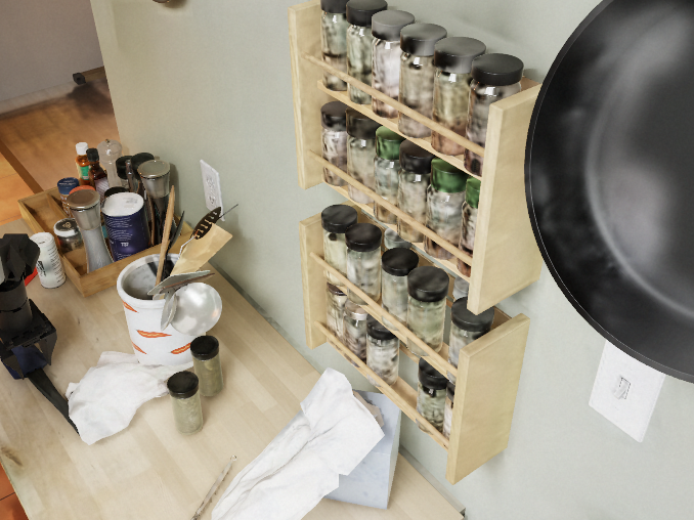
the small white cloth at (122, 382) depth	129.6 centimetres
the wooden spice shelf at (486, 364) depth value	86.4 centimetres
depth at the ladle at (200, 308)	121.5 centimetres
